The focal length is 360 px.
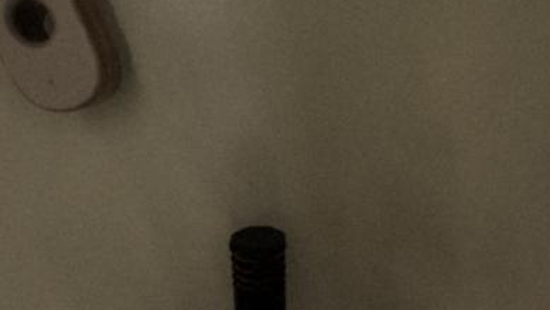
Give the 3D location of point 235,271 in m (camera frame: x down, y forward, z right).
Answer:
(0.038, 0.114, -0.013)

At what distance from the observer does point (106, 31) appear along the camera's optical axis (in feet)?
0.35

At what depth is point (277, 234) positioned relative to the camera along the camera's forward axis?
4.70 inches

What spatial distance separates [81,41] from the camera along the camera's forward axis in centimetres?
9.6

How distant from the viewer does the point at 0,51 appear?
97mm

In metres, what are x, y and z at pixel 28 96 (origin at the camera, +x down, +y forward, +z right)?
(-0.014, 0.100, -0.065)

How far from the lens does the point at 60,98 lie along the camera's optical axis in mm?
100

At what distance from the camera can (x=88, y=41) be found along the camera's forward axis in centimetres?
9.7

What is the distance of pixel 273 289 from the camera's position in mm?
115

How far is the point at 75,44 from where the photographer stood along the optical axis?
97 mm

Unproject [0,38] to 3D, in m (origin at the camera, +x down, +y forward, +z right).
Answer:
(-0.028, 0.096, -0.069)

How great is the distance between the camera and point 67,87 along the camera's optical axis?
0.325 feet
